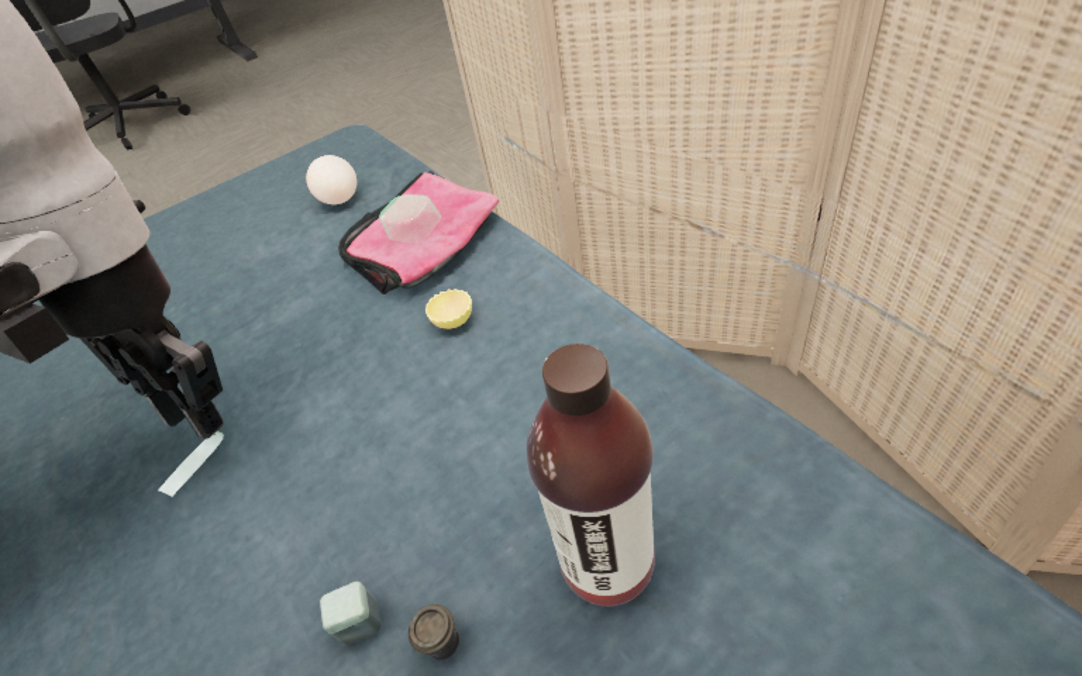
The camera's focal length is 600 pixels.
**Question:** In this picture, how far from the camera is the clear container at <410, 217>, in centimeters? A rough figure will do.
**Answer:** 65

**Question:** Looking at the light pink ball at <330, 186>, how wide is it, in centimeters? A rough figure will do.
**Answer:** 6

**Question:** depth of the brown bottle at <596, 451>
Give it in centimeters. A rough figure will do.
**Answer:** 28

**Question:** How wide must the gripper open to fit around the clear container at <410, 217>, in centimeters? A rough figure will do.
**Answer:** 6

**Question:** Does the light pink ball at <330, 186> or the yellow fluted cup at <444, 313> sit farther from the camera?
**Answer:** light pink ball

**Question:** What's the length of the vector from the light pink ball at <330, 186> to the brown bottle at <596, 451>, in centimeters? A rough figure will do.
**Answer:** 62

